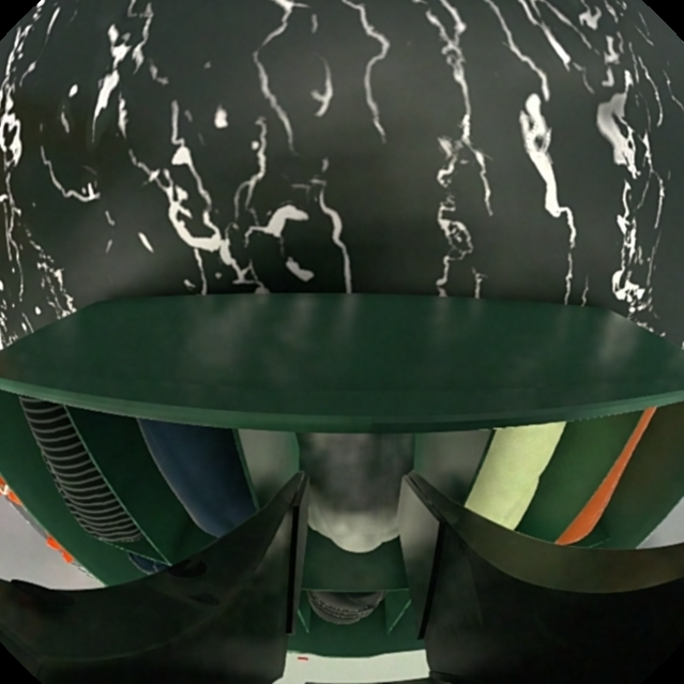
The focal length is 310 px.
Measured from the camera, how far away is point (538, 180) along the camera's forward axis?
98mm

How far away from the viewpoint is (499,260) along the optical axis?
0.114 metres

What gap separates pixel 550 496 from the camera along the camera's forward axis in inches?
4.18

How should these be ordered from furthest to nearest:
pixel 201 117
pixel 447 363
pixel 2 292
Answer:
1. pixel 2 292
2. pixel 201 117
3. pixel 447 363

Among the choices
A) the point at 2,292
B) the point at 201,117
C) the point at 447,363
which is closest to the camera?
the point at 447,363

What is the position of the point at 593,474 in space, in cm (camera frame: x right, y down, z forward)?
(9.3, 4.9, 8.2)

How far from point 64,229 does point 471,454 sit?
0.196 meters

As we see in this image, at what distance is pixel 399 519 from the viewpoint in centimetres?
10.2

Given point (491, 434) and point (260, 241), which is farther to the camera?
point (260, 241)

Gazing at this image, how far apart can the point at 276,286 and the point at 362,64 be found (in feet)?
0.307

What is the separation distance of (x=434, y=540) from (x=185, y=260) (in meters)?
0.130

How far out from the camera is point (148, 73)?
7.8 cm

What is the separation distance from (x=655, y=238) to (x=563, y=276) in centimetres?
7.5

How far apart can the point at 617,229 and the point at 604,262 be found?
19 millimetres

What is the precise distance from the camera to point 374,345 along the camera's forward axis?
0.070 meters

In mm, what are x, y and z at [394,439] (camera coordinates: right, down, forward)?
(16, 30, 93)

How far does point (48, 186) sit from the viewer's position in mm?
95

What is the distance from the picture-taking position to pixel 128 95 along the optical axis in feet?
0.269

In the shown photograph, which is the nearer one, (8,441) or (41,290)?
(8,441)

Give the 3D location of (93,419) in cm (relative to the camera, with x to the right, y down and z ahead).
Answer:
(-8.1, 2.5, 7.8)

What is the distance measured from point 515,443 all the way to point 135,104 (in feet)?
0.645

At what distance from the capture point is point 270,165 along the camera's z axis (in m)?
0.100

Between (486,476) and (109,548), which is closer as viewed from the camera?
(486,476)
